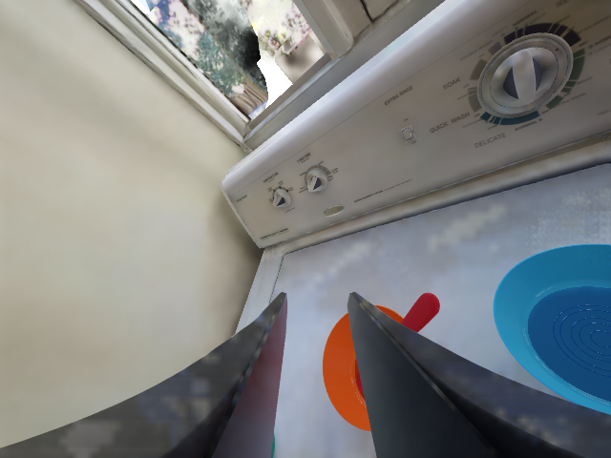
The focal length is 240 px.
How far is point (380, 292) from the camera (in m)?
0.34
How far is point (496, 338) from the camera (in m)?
0.23
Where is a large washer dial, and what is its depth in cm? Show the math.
Position in the image: (515, 76)
Opposite edges: (507, 50), (542, 102)
Size in pixels = sqrt((542 - 507)^2 + (102 - 50)^2) = 63 px
Real size ≈ 6.7 cm
Depth = focal length * real size / size in pixels = 240 * 6.7 / 63 = 25.5 cm
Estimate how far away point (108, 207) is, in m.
0.46
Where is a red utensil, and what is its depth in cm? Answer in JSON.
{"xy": [431, 305], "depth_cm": 22.1}
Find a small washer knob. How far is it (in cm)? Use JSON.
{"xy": [316, 180], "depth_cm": 42.2}
